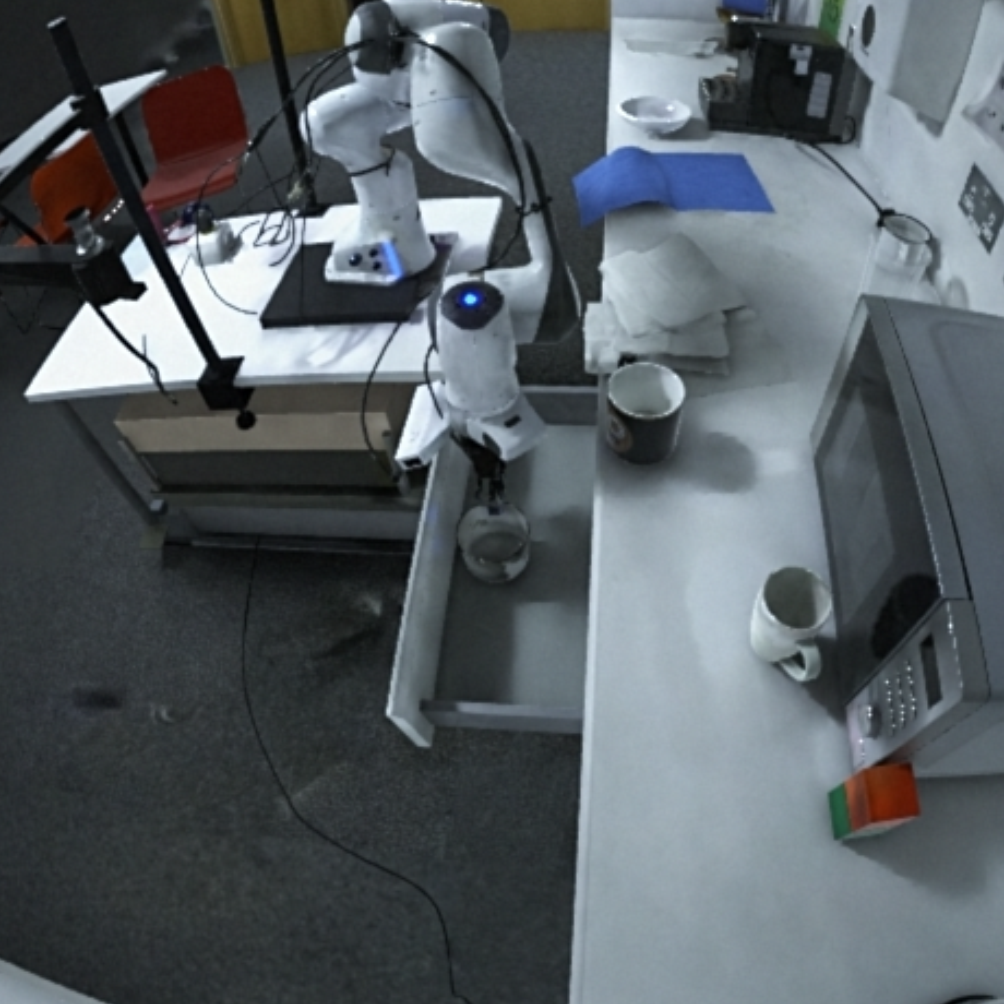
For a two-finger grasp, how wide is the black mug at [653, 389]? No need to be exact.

about 3in

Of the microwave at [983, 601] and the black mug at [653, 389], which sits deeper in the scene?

the black mug

